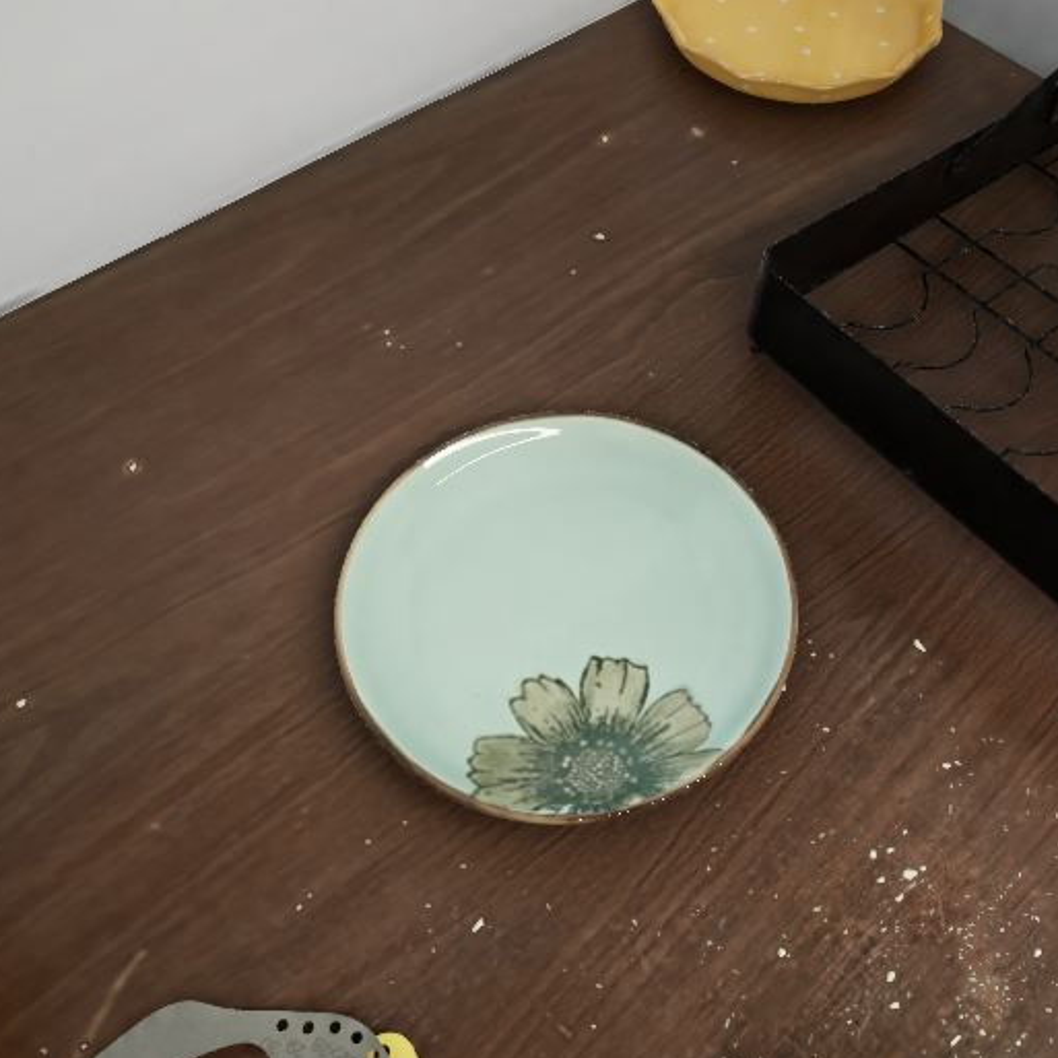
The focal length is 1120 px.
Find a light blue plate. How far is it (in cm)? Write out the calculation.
Location: (526, 594)
Endpoints: (334, 617), (797, 617)
Apparent span = 797 - 334 = 463 px
Real span: about 20.0 cm
Depth = focal length * real span / apparent span = 1120 * 20.0 / 463 = 48.4 cm
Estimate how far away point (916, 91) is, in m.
0.74
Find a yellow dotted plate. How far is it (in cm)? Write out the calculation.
Location: (875, 3)
Endpoints: (657, 10), (941, 10)
Apparent span = 941 - 657 = 284 px
Real span: about 19.2 cm
Depth = focal length * real span / apparent span = 1120 * 19.2 / 284 = 75.7 cm
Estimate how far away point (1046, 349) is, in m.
0.59
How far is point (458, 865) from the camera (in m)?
0.44
